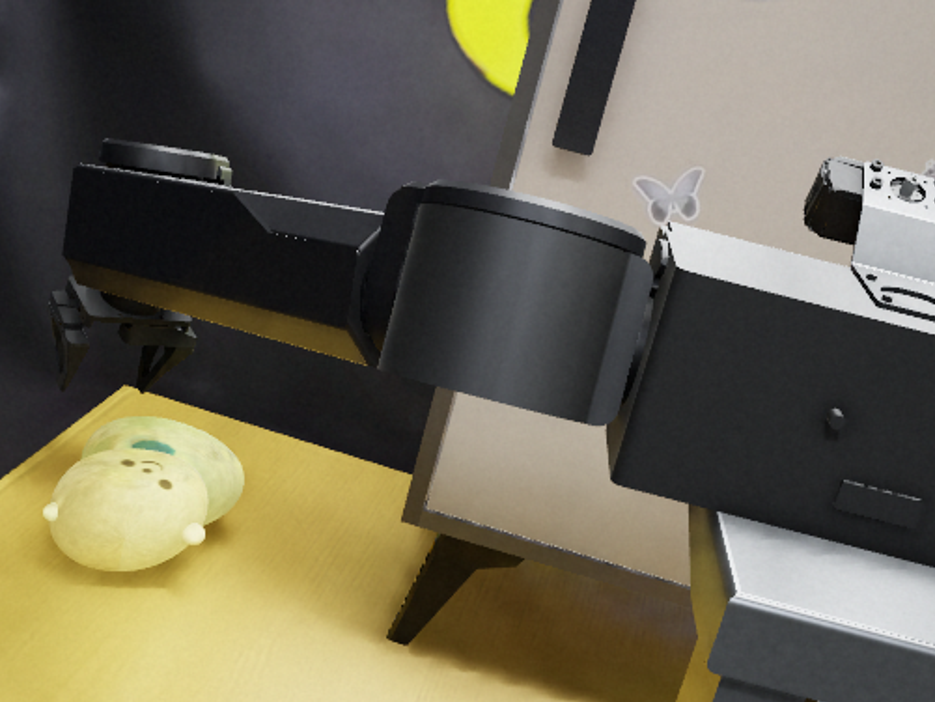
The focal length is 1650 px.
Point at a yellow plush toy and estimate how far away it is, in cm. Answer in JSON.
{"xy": [111, 514], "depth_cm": 134.8}
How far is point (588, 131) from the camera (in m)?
1.20
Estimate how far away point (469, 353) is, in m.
0.82
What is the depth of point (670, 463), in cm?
82.7
